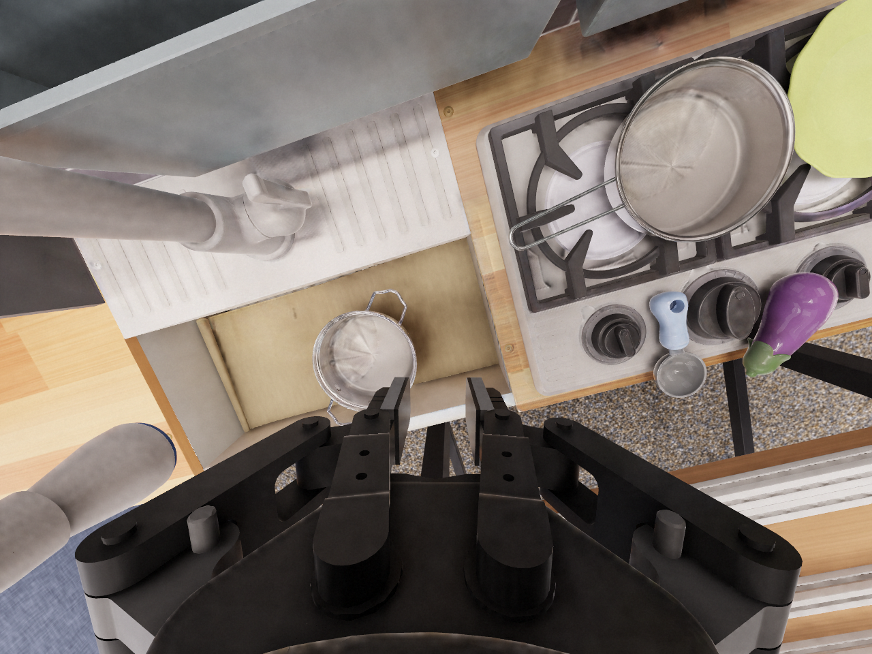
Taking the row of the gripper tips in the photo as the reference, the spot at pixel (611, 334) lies above it.
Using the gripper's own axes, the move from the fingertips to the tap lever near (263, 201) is 3.7 inches to the left, 3.7 inches up and 1.9 inches forward.
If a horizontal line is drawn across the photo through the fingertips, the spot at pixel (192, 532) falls below it.
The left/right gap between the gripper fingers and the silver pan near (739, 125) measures 7.4 inches to the right.
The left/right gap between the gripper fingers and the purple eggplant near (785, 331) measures 9.6 inches to the right.
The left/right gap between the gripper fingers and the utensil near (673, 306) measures 7.1 inches to the right.
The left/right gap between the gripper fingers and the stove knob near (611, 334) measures 5.1 inches to the right.
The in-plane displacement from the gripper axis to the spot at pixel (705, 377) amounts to 8.0 inches to the right and 0.9 inches down.
